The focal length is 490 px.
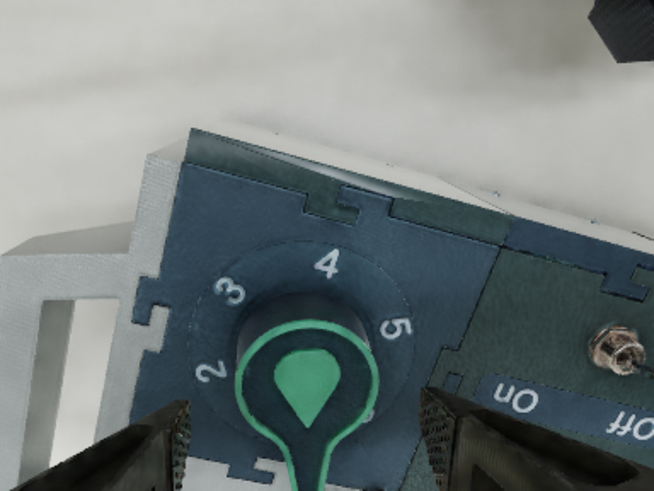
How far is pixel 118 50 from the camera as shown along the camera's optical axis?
19.9 centimetres

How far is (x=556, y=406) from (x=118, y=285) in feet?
0.503

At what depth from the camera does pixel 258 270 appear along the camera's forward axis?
149 millimetres

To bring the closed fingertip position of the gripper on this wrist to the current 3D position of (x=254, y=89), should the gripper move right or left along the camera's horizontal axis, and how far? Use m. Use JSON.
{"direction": "left", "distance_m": 0.026}

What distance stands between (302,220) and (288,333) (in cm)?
3.4

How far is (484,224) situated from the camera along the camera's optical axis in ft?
0.494

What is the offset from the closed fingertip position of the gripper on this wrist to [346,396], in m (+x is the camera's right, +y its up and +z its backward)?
(0.011, 0.003, -0.010)

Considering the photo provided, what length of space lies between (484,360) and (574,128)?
126 mm

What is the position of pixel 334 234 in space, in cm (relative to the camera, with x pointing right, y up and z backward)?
(0.2, 0.3, -14.8)

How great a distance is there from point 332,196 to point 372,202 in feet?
0.040

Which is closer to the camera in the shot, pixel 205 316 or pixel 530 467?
pixel 530 467

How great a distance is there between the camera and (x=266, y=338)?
0.133 m

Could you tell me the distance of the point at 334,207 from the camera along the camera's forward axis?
0.144 m

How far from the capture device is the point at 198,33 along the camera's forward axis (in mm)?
200

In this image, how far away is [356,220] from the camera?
14.7cm

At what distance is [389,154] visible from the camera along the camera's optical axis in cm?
22.4

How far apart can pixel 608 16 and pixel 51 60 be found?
0.202 m

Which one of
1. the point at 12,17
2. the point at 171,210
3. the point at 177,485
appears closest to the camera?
the point at 177,485

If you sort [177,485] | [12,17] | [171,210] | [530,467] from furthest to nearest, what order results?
[12,17]
[171,210]
[177,485]
[530,467]

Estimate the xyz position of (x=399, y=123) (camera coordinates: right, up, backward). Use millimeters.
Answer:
(32, 55, -220)

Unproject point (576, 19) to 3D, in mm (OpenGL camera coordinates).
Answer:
(106, 96, -214)

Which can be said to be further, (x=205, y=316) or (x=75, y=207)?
(x=75, y=207)

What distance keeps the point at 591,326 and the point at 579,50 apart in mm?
125

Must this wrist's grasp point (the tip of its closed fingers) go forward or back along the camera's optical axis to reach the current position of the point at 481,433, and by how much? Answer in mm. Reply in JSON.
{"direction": "back", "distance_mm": 29}

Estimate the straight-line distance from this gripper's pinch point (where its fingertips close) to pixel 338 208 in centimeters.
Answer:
5.9

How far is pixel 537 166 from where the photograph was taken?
232 mm

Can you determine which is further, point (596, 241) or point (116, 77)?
point (116, 77)
